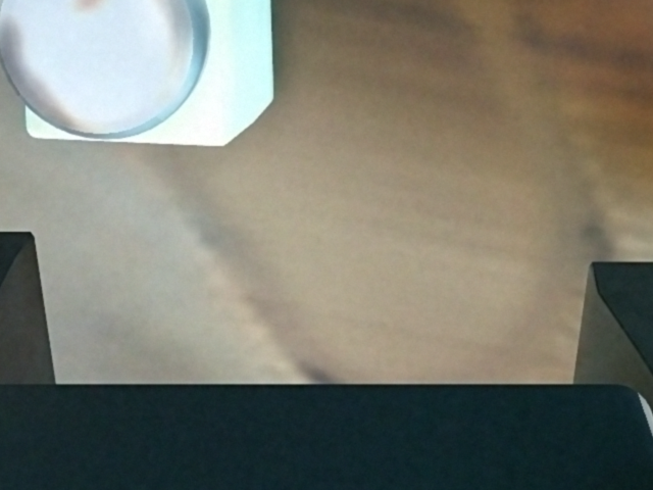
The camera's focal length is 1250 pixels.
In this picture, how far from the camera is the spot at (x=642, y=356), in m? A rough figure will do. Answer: Approximately 0.10 meters.
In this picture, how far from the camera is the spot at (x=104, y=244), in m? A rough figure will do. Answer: Approximately 0.24 meters.
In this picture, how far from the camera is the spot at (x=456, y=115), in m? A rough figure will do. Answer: Approximately 0.23 meters.
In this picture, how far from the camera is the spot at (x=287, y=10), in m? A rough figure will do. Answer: Approximately 0.23 meters.
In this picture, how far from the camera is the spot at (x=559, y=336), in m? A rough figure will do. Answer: Approximately 0.24 meters.
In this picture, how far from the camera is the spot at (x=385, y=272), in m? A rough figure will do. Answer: Approximately 0.24 meters.
